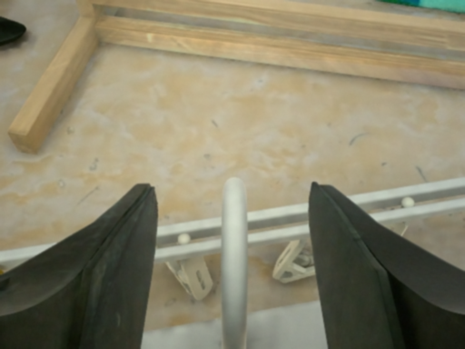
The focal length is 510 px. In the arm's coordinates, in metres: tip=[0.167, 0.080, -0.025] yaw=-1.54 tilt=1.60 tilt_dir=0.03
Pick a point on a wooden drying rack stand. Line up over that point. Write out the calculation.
Wooden drying rack stand: at (54, 93)
Going straight down, the gripper lands at: (233, 251)
Error right in the picture ~ -0.128 m
Error up in the picture ~ 0.184 m
Picture right, in the arm's axes = (cos(yaw), sin(yaw)) = (cos(-1.54), sin(-1.54)) = (0.031, -1.000)
Picture up, in the arm's axes = (-sin(yaw), cos(yaw)) = (1.000, 0.031)
Move = error right * picture right + error up * picture up = -0.128 * (0.031, -1.000) + 0.184 * (1.000, 0.031) = (0.180, 0.134) m
Goal = tip + move = (0.167, 0.080) + (0.180, 0.134) = (0.347, 0.214) m
Length of the move = sqrt(0.180**2 + 0.134**2) = 0.224 m
Lined up already (within 0.02 m)? 0.224 >= 0.02, so no
